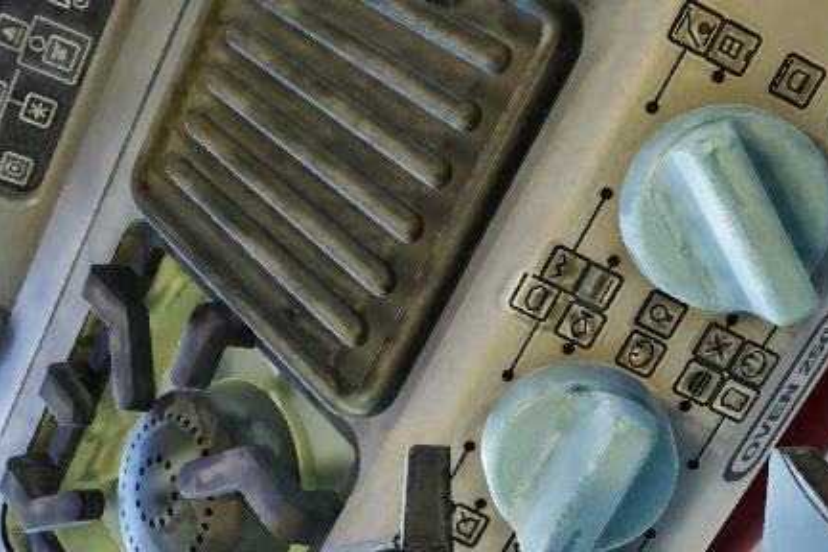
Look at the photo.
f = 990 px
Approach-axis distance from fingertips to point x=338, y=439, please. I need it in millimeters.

103mm

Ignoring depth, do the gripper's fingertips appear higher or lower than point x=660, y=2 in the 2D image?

lower

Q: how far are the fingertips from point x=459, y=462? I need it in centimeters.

5.3cm

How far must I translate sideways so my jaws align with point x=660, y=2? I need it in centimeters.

1.5cm to the right

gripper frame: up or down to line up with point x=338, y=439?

down

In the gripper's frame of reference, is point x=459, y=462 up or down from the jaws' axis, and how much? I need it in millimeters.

15mm down

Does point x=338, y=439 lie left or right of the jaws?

left

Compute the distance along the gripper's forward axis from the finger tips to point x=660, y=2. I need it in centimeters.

4.7cm

